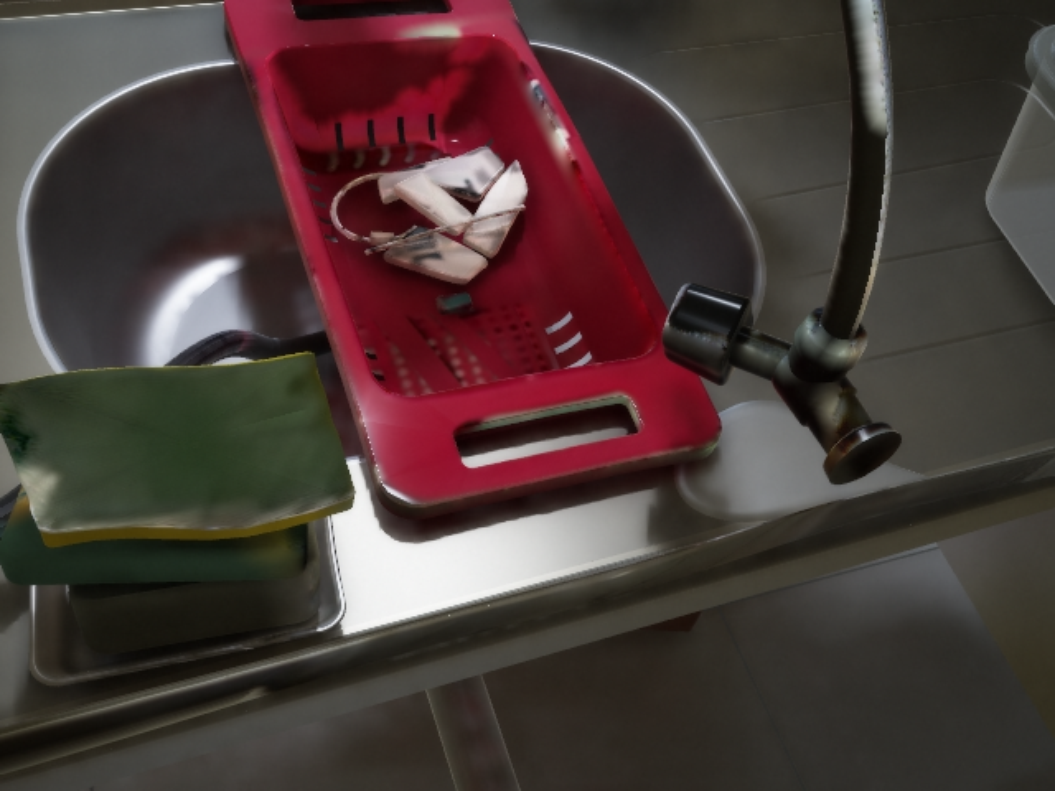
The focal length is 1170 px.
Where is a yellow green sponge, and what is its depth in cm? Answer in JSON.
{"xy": [117, 429], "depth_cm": 44.6}
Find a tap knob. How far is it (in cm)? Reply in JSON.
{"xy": [698, 338], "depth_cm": 55.7}
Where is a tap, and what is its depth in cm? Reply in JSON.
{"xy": [806, 389], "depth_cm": 54.8}
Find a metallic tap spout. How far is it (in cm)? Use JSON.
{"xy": [869, 37], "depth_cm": 46.1}
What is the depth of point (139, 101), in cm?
77.1
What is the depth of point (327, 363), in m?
0.832
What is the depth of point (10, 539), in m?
0.464
